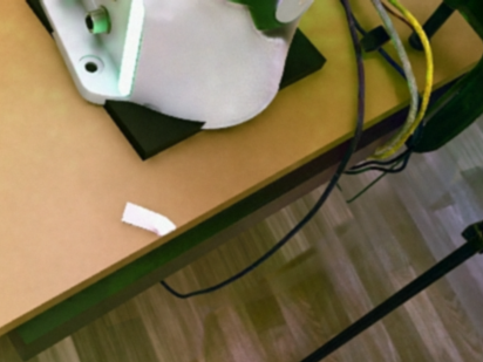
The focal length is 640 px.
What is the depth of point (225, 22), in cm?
36.1
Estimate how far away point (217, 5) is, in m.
0.351
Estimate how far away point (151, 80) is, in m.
0.403
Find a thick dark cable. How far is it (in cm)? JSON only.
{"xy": [252, 266], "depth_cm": 63.8}
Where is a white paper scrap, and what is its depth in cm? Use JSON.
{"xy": [157, 226], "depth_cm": 40.0}
